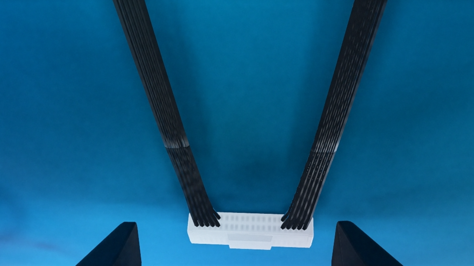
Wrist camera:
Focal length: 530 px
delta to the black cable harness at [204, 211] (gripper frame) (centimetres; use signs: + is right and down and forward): [-0.7, -0.4, +0.6]
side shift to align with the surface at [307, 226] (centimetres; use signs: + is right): +1.6
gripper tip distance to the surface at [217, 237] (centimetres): 1.2
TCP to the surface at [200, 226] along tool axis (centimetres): 0.9
